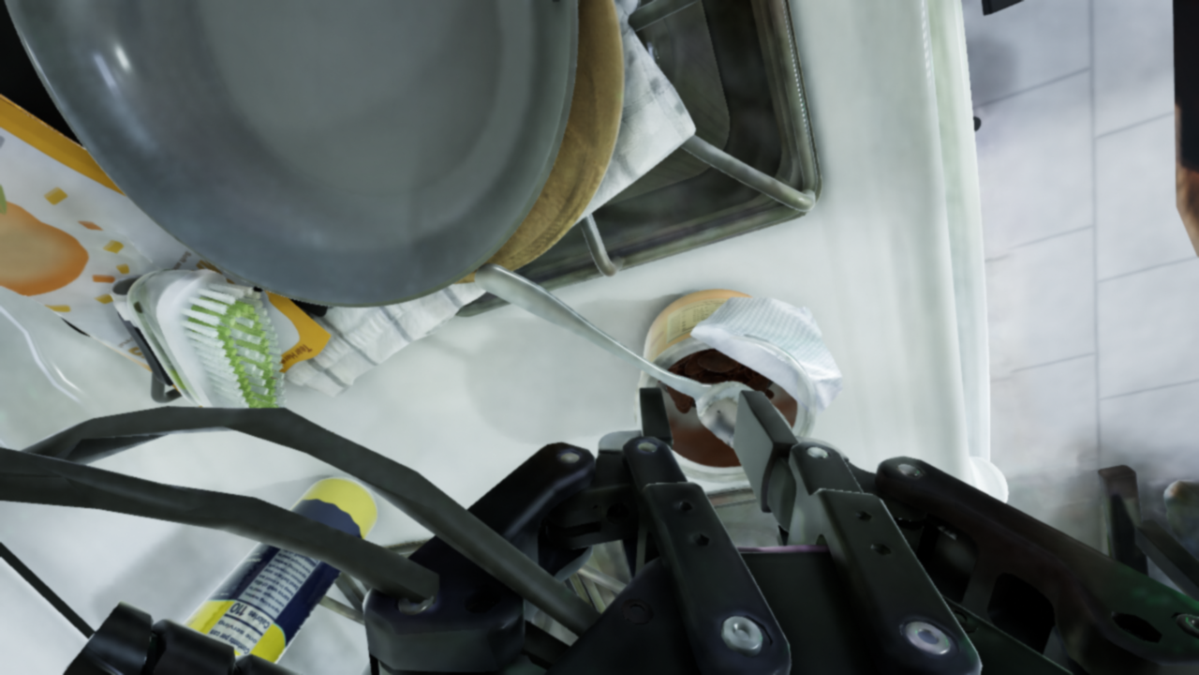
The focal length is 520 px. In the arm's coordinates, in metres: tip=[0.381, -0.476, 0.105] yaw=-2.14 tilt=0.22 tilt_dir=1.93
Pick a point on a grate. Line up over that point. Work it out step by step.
Grate: at (607, 268)
Where the gripper would land: (692, 333)
Offset right in the image ≈ -0.043 m
Offset up in the image ≈ 0.015 m
Image right, in the arm's axes = (cos(yaw), sin(yaw)) = (cos(-2.14), sin(-2.14)) = (-0.539, -0.842)
Image up, in the arm's axes = (-sin(yaw), cos(yaw)) = (0.842, -0.539)
Move = offset right · image right + offset up · image up = -0.043 · (-0.539, -0.842) + 0.015 · (0.842, -0.539) = (0.036, 0.028) m
Target = tip + move = (0.381, -0.476) + (0.036, 0.028) = (0.417, -0.448) m
Length of the move = √(0.036² + 0.028²) = 0.046 m
Lined up before moving (within 0.02 m)? 0.046 ≥ 0.02, so no
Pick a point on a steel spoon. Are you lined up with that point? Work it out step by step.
Steel spoon: at (713, 407)
Where the gripper would land: (692, 333)
Offset right in the image ≈ 0.017 m
Offset up in the image ≈ -0.047 m
Image right, in the arm's axes = (cos(yaw), sin(yaw)) = (cos(-2.14), sin(-2.14)) = (-0.539, -0.842)
Image up, in the arm's axes = (-sin(yaw), cos(yaw)) = (0.842, -0.539)
Move = offset right · image right + offset up · image up = 0.017 · (-0.539, -0.842) + (-0.047) · (0.842, -0.539) = (-0.049, 0.011) m
Target = tip + move = (0.381, -0.476) + (-0.049, 0.011) = (0.332, -0.465) m
Length of the move = √((-0.049)² + 0.011²) = 0.050 m
Lined up (within 0.02 m)? 0.050 ≥ 0.02, so no
